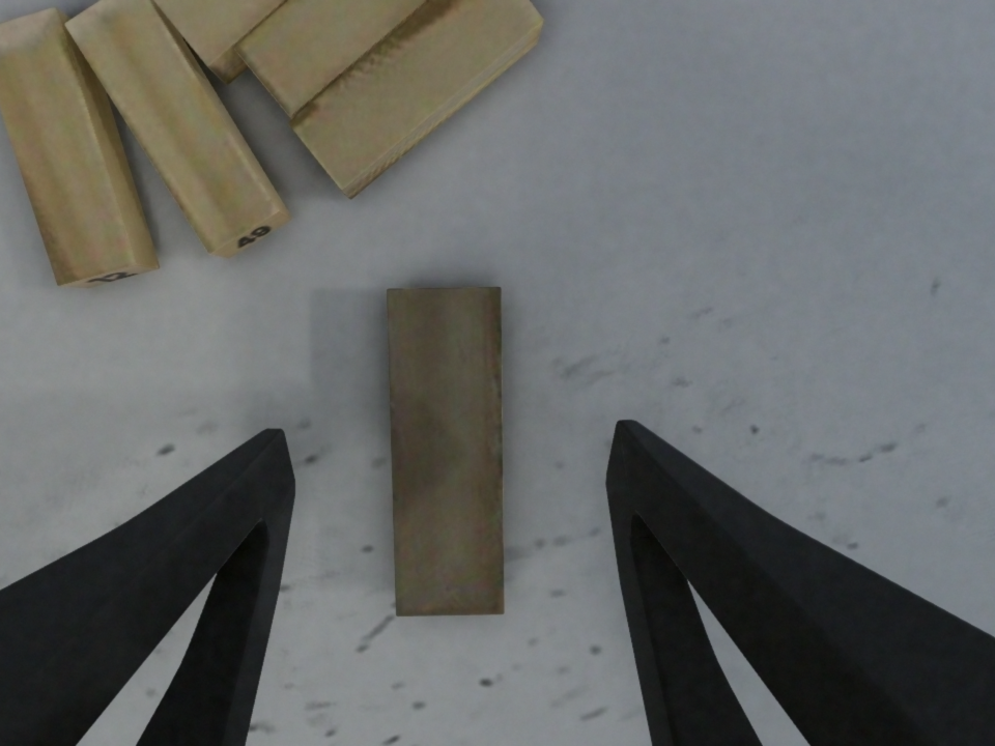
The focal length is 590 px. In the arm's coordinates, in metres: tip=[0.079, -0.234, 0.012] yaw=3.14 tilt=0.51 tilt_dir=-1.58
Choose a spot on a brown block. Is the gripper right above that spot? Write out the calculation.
Brown block: pixel (441, 406)
Where the gripper would land: (449, 431)
Offset right in the image ≈ -0.002 m
Offset up in the image ≈ 0.005 m
Image right, in the arm's axes = (cos(yaw), sin(yaw)) = (cos(3.14), sin(3.14)) = (-1.000, 0.002)
Image up, in the arm's axes = (-sin(yaw), cos(yaw)) = (-0.002, -1.000)
Move = offset right × image right + offset up × image up = -0.002 × (-1.000, 0.002) + 0.005 × (-0.002, -1.000) = (0.002, -0.005) m
Goal = tip + move = (0.079, -0.234) + (0.002, -0.005) = (0.081, -0.239) m
Distance to move = √(0.002² + (-0.005)²) = 0.005 m
Lined up (within 0.02 m)? 0.005 < 0.02, so yes
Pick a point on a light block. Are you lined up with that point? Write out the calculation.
Light block: pixel (223, 224)
Where the gripper would land: (449, 431)
Offset right in the image ≈ -0.045 m
Offset up in the image ≈ 0.041 m
Image right, in the arm's axes = (cos(yaw), sin(yaw)) = (cos(3.14), sin(3.14)) = (-1.000, 0.002)
Image up, in the arm's axes = (-sin(yaw), cos(yaw)) = (-0.002, -1.000)
Move = offset right × image right + offset up × image up = -0.045 × (-1.000, 0.002) + 0.041 × (-0.002, -1.000) = (0.045, -0.041) m
Goal = tip + move = (0.079, -0.234) + (0.045, -0.041) = (0.124, -0.275) m
Distance to move = √(0.045² + (-0.041)²) = 0.061 m
Lined up (within 0.02 m)? 0.061 ≥ 0.02, so no
